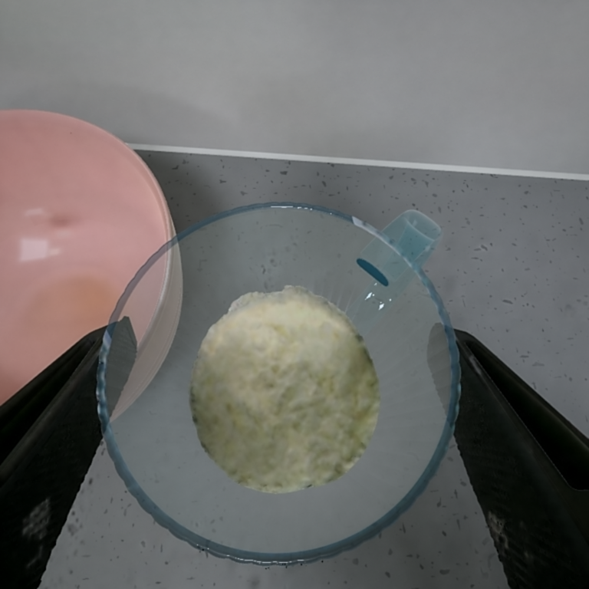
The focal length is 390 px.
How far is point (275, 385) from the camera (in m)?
0.140
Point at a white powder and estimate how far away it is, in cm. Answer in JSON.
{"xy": [262, 359], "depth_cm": 14.2}
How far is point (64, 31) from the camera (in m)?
0.178
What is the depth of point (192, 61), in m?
0.186
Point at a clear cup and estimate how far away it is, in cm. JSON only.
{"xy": [249, 246], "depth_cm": 11.7}
